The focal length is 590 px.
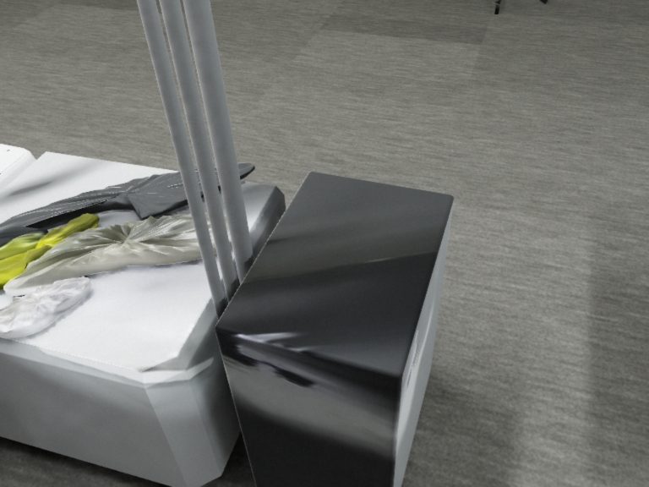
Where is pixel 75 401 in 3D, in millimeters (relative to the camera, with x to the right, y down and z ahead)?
(-540, 342, 1270)

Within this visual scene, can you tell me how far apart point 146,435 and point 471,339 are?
1.026 meters

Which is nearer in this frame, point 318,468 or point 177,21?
point 177,21

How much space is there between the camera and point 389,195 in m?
1.319

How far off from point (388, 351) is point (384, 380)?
0.050 meters

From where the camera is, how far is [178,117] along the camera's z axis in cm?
89.2

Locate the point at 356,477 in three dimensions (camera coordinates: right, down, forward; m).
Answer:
(0.068, 0.502, 1.257)

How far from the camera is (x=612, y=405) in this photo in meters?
1.649

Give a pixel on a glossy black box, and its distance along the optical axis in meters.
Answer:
[317, 331], 1.039 meters

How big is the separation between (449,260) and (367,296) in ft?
3.515

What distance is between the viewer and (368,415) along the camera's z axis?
1.076m

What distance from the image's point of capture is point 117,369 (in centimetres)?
113.9

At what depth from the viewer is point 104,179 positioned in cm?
159.5

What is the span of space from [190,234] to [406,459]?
0.770 m

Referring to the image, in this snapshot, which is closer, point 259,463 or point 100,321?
point 100,321

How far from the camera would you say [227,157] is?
1068 mm

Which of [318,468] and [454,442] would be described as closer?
[318,468]

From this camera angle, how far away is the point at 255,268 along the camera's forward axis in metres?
1.164
